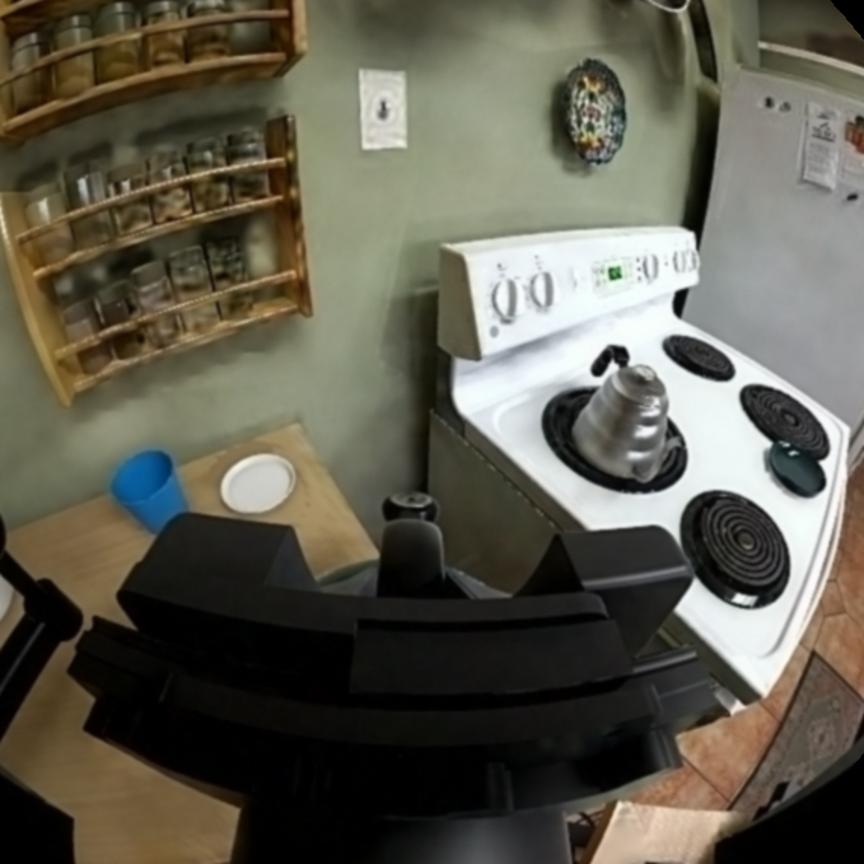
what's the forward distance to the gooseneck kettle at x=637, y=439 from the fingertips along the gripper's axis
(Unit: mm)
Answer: Approx. 278 mm.
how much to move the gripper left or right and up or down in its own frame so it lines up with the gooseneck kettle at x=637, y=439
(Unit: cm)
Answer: It's 28.2 cm right and 10.8 cm down in the gripper's frame.
